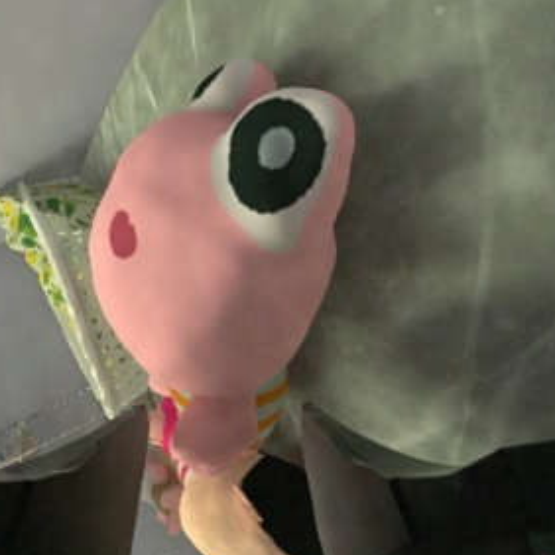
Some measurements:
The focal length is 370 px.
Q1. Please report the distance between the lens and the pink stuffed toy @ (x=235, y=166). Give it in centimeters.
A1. Maybe 9.0 centimeters.

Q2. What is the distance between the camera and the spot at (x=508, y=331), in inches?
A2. That's 4.1 inches.

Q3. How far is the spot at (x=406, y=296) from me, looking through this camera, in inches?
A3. Somewhere near 5.3 inches.

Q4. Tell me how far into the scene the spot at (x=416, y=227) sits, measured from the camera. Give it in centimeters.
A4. 12.2 centimeters, roughly.

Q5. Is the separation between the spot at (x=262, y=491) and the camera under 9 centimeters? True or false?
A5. false

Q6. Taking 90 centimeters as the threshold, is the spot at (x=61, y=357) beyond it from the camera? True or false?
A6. false

